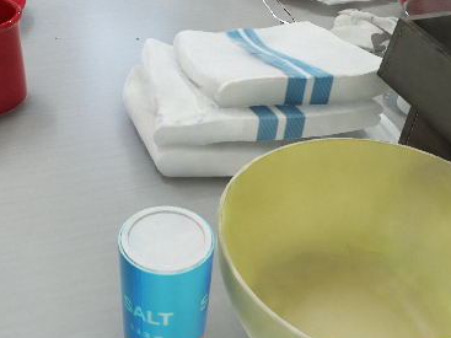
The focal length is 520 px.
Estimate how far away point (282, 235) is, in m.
0.314
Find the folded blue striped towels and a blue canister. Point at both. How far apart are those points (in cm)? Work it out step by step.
Folded blue striped towels: at (334, 79), depth ≈ 39.2 cm
Blue canister: at (155, 326), depth ≈ 22.4 cm
Gap in the image plane ≈ 18.8 cm
Depth gap = 39.2 - 22.4 = 16.8 cm
Straight-line distance = sqrt(gap in the image plane^2 + depth gap^2) = sqrt(18.8^2 + 16.8^2) = 25.2 cm
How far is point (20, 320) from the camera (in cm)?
29.3
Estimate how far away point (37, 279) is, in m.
0.316
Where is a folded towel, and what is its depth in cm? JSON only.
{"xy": [199, 123], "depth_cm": 37.7}
